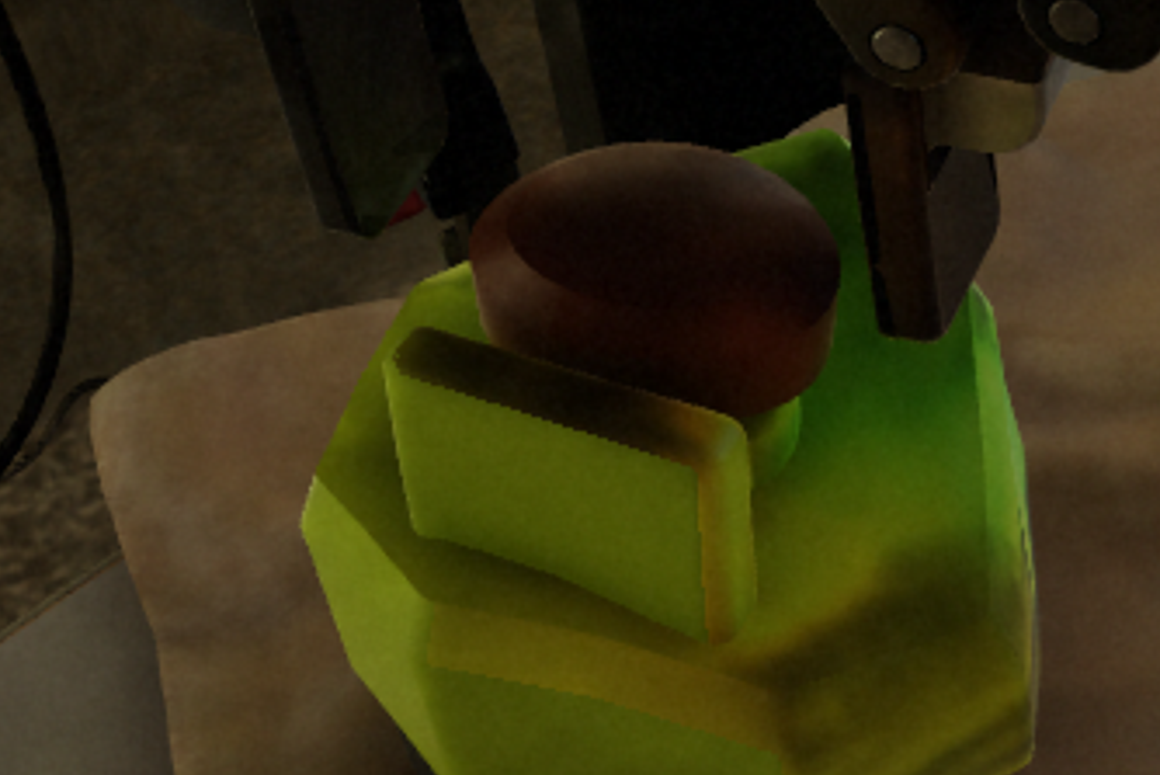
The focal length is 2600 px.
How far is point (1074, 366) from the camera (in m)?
0.383
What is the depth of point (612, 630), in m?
0.275
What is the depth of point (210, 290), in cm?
148.4
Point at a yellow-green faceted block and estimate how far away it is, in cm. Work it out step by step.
Pixel: (678, 606)
Edge pixels: (326, 592), (1020, 436)
Span in the image = √((1020 - 326)² + (592 - 436)²) = 711 px
True span ≈ 8.0 cm
Distance = focal length × true span / span in the image = 2600 × 8.0 / 711 = 29.3 cm
